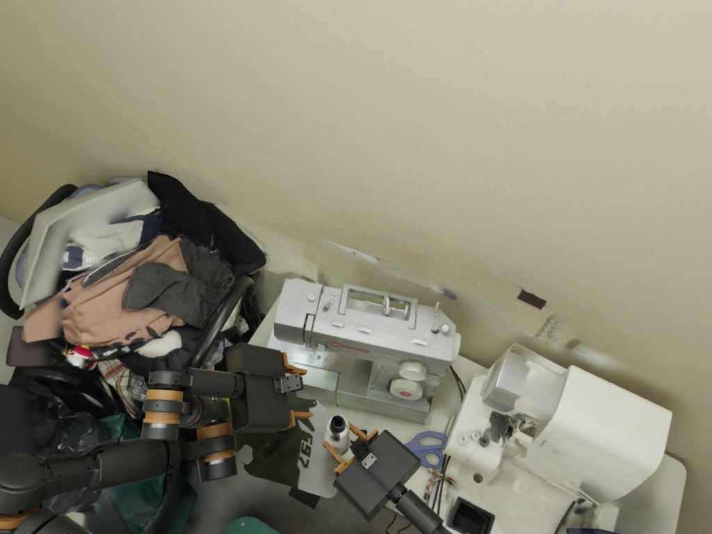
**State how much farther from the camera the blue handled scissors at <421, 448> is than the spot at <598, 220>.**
0.41 m

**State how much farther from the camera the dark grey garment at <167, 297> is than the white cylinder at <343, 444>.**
0.32 m

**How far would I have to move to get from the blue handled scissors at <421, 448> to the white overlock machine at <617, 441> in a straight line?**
0.43 m

